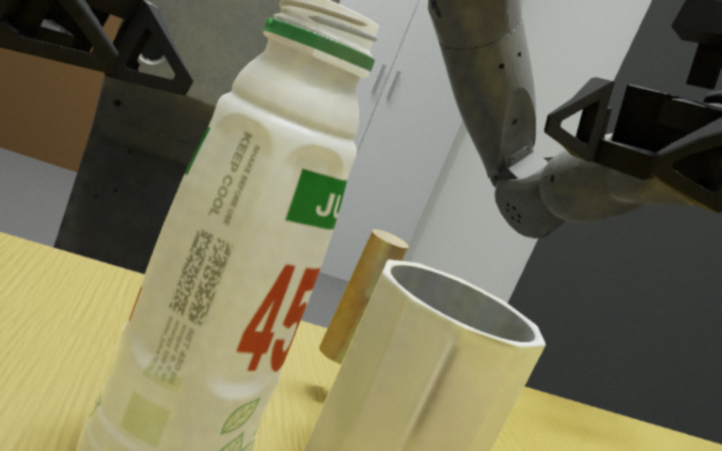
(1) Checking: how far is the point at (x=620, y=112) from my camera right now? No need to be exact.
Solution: 54 centimeters.
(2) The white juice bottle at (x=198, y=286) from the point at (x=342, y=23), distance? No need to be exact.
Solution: 10 centimeters.
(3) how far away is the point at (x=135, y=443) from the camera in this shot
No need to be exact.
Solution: 23 centimeters.
